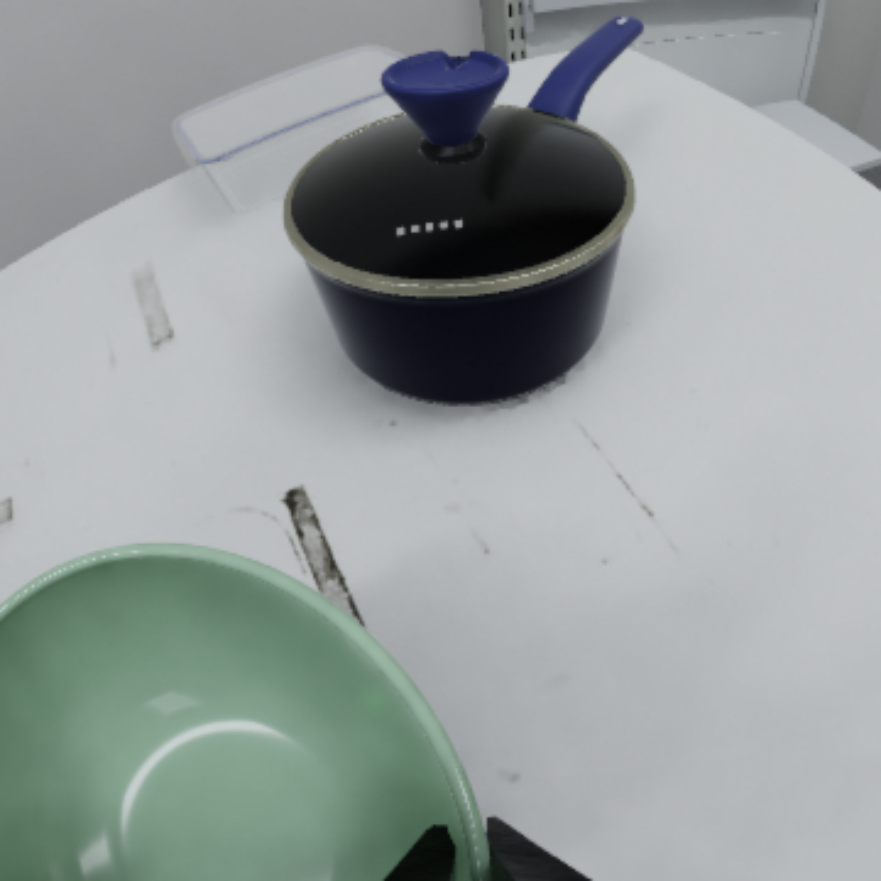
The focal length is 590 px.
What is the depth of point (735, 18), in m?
1.007
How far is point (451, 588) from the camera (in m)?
0.237
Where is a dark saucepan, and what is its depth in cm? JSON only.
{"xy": [490, 356], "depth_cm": 24.8}
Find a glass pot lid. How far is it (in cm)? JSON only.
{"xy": [566, 199], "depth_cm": 22.5}
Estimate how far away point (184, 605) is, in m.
0.130
